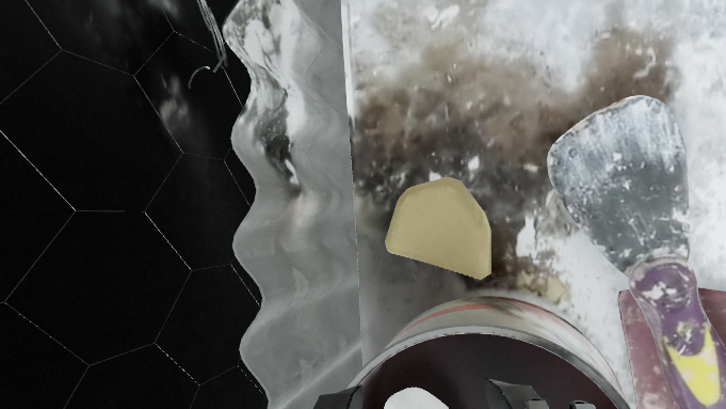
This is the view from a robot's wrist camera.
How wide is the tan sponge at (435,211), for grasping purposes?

My estimate is 57 mm.

